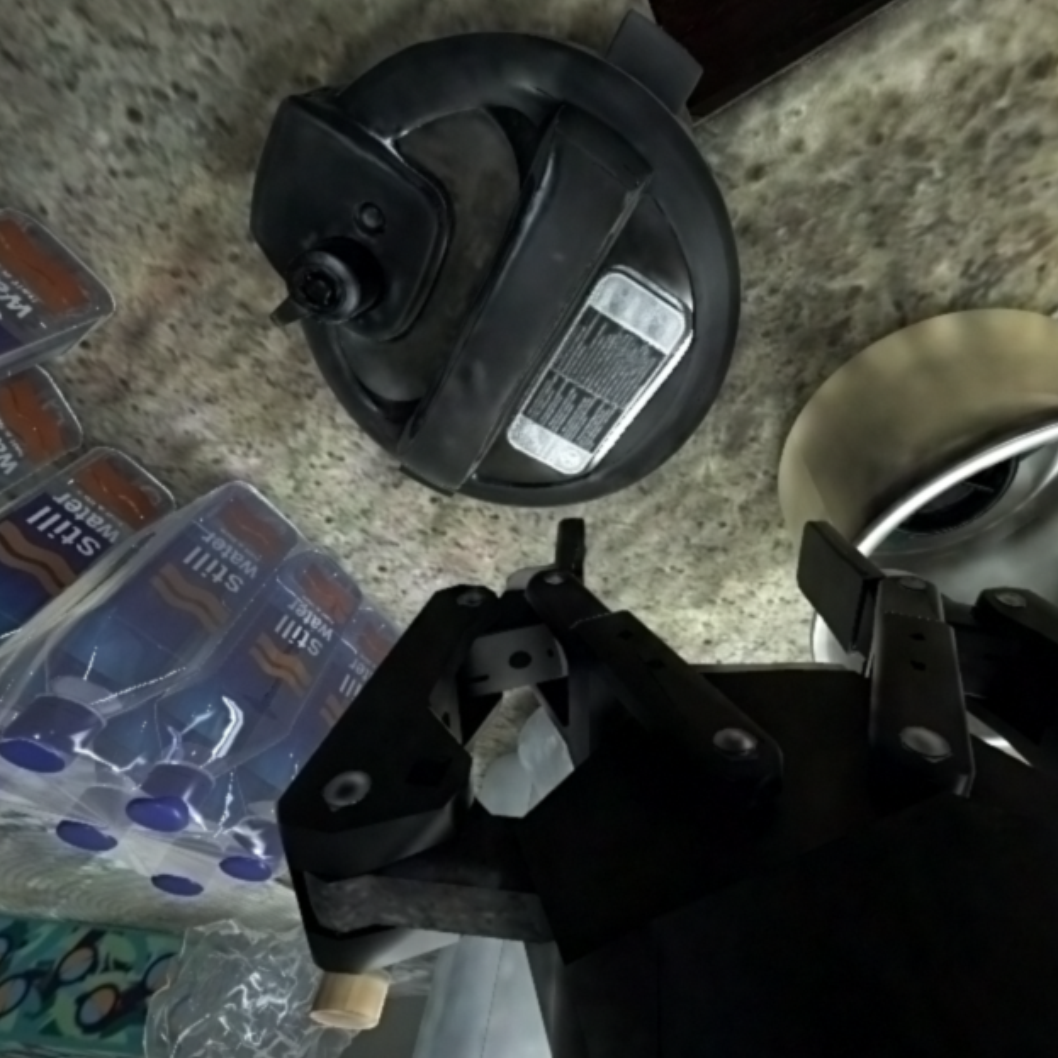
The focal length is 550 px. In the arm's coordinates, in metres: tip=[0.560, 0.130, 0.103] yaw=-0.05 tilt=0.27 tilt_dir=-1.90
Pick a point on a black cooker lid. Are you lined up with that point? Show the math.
Black cooker lid: at (506, 315)
Spot straight below the gripper: (669, 385)
Offset right in the picture ≈ -0.068 m
Offset up in the picture ≈ 0.045 m
Picture right, in the arm's axes = (cos(yaw), sin(yaw)) = (cos(-0.05), sin(-0.05)) = (0.999, -0.050)
Picture up, in the arm's axes = (-sin(yaw), cos(yaw)) = (0.050, 0.999)
Move = offset right · picture right + offset up · picture up = -0.068 · (0.999, -0.050) + 0.045 · (0.050, 0.999) = (-0.066, 0.048) m
New position = tip + move = (0.560, 0.130) + (-0.066, 0.048) = (0.494, 0.178) m
Length of the move = √((-0.066)² + 0.048²) = 0.082 m
Lined up (within 0.02 m)? 0.082 ≥ 0.02, so no
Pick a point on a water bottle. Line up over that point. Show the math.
Water bottle: at (68, 518)
Spot straight below the gripper: (669, 385)
Offset right in the picture ≈ -0.343 m
Offset up in the picture ≈ -0.099 m
Picture right, in the arm's axes = (cos(yaw), sin(yaw)) = (cos(-0.05), sin(-0.05)) = (0.999, -0.050)
Picture up, in the arm's axes = (-sin(yaw), cos(yaw)) = (0.050, 0.999)
Move = offset right · picture right + offset up · picture up = -0.343 · (0.999, -0.050) + (-0.099) · (0.050, 0.999) = (-0.348, -0.082) m
New position = tip + move = (0.560, 0.130) + (-0.348, -0.082) = (0.212, 0.048) m
Length of the move = √((-0.348)² + (-0.082)²) = 0.358 m
Lined up before moving (within 0.02 m)? 0.358 ≥ 0.02, so no
